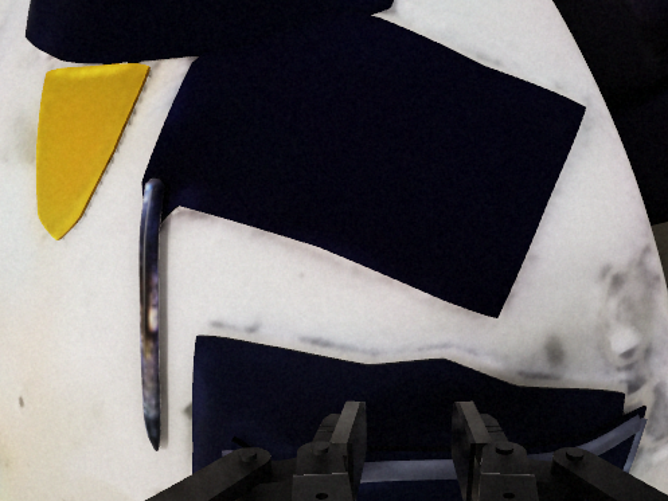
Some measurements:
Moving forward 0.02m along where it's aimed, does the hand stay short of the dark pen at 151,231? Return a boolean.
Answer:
True
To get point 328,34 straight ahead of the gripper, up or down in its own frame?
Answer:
Up
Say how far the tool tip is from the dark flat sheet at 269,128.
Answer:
Approximately 0.148m
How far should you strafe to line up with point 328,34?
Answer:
Left: 0.039m
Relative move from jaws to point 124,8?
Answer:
Left: 0.145m, up: 0.197m, forward: 0.033m
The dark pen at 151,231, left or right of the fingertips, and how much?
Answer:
Left: 0.120m
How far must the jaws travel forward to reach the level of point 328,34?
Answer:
Approximately 0.059m
